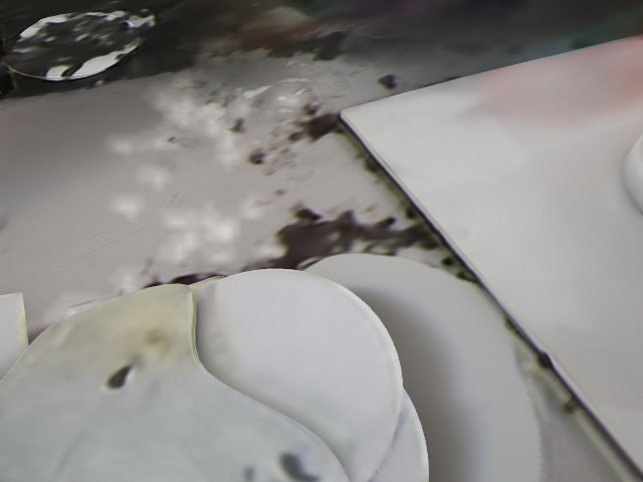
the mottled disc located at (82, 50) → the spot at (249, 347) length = 45.3cm.
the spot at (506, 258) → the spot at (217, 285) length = 21.5cm.
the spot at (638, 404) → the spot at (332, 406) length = 19.6cm.
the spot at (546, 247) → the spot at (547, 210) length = 4.2cm.
